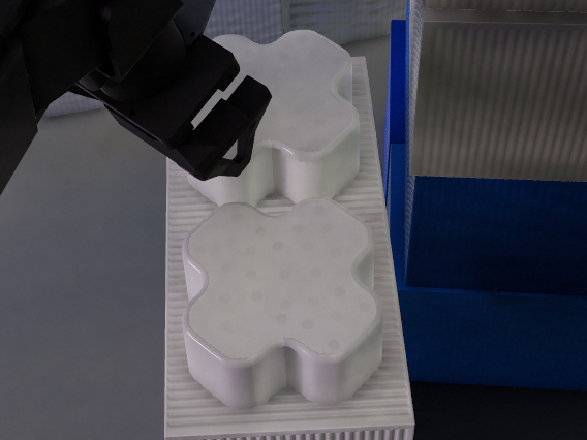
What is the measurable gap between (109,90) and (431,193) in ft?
0.90

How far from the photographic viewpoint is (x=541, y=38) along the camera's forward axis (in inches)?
27.98

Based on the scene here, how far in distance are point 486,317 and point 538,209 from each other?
0.15 meters

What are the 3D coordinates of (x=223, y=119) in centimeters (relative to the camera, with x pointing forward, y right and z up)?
(68.9, -4.0, 5.8)

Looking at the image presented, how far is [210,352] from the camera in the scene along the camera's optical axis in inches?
27.27

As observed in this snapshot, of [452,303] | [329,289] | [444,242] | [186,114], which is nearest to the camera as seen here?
[186,114]

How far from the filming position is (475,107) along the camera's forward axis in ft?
2.51

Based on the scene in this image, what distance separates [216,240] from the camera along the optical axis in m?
0.74

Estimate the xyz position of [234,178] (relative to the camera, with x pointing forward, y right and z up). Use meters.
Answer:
(0.786, -0.039, 0.027)

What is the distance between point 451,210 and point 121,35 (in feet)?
1.11

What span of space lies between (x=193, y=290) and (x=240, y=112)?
12.7cm

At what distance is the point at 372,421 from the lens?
720 millimetres

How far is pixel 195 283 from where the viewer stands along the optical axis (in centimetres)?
74.0

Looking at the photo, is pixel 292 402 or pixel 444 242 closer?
pixel 292 402

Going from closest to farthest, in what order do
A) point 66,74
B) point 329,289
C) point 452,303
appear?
1. point 66,74
2. point 329,289
3. point 452,303

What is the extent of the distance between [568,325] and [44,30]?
0.56 meters

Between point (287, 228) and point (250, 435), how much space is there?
0.13 meters

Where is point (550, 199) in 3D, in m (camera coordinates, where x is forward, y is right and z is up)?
(0.845, 0.178, 0.014)

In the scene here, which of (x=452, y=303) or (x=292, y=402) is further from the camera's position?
(x=452, y=303)

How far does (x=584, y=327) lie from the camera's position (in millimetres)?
978

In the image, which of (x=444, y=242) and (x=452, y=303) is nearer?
(x=444, y=242)

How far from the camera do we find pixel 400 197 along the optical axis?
1.00 m

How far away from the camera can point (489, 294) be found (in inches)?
37.33
